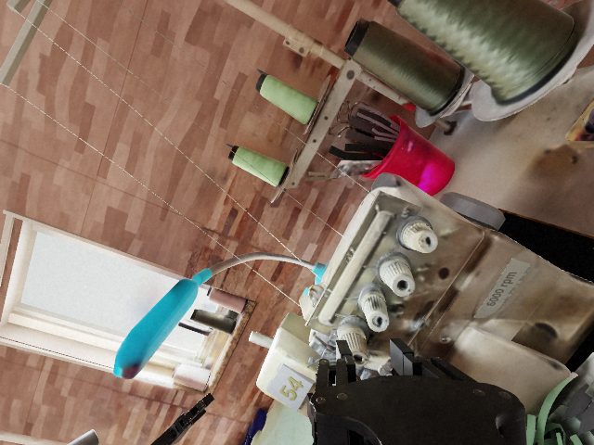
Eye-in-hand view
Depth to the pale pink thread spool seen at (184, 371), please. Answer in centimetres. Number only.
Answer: 75.1
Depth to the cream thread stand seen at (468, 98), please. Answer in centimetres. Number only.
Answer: 35.0
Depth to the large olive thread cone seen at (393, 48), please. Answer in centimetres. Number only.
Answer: 35.1
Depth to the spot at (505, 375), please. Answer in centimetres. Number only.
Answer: 21.1
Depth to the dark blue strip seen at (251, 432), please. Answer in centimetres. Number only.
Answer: 76.8
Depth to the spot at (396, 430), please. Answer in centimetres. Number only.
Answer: 9.1
